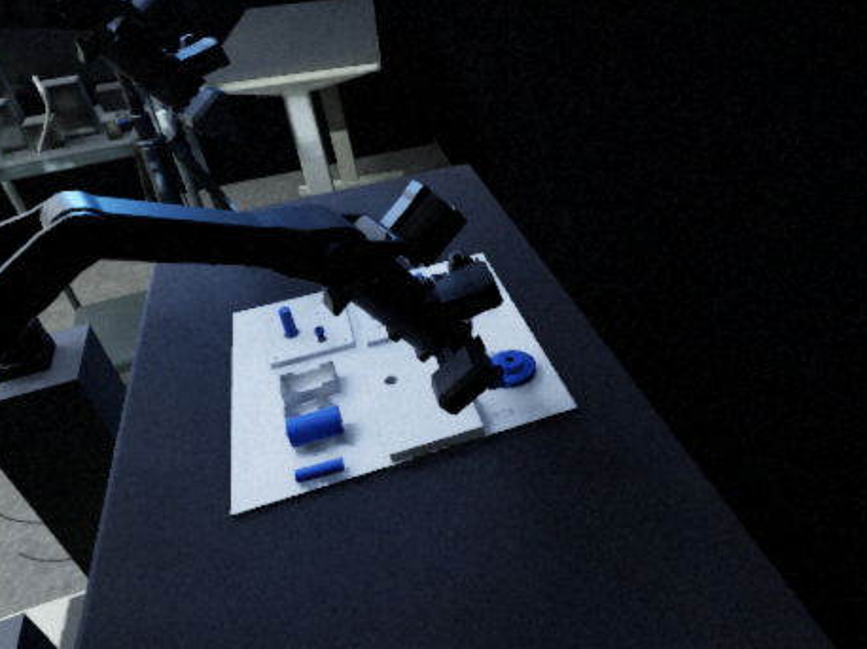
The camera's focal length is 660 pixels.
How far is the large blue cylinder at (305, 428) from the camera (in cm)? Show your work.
True span: about 6.1 cm
Endpoints: (285, 434), (342, 418)
Span in the image = sqrt((342 - 285)^2 + (434 - 418)^2) = 59 px
Distance = focal length * true span / span in the image = 660 * 6.1 / 59 = 68.2 cm
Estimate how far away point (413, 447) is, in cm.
71.3
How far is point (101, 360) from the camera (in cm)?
99.5
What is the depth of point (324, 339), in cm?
88.8
